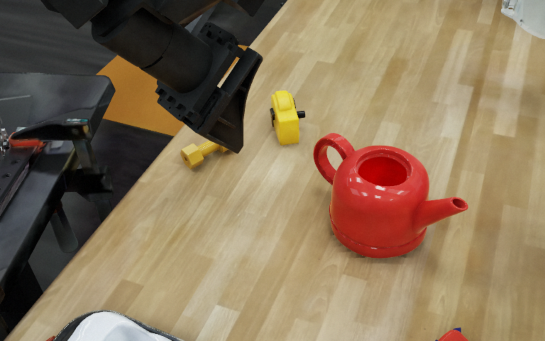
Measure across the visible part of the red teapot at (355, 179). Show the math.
Actual size: about 15.9 cm
Endpoints: (315, 144), (423, 240)
Size in pixels = sqrt((423 - 315)^2 + (240 - 144)^2) = 144 px
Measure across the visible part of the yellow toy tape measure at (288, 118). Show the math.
Actual size: about 7.1 cm
Endpoints: (285, 90), (291, 144)
Size in pixels = sqrt((291 - 285)^2 + (144 - 90)^2) = 54 px
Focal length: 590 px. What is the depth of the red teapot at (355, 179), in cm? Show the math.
Depth = focal length * actual size / size in pixels = 590 * 15.9 / 144 = 65.1 cm
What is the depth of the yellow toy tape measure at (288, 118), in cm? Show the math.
Depth = focal length * actual size / size in pixels = 590 * 7.1 / 54 = 77.6 cm
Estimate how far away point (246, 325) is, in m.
0.581
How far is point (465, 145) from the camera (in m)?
0.768
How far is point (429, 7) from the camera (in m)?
1.050
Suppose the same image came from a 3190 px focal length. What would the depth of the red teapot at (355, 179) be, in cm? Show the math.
Depth = focal length * actual size / size in pixels = 3190 * 15.9 / 144 = 352.2 cm
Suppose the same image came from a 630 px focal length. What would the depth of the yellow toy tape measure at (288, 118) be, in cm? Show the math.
Depth = focal length * actual size / size in pixels = 630 * 7.1 / 54 = 82.8 cm
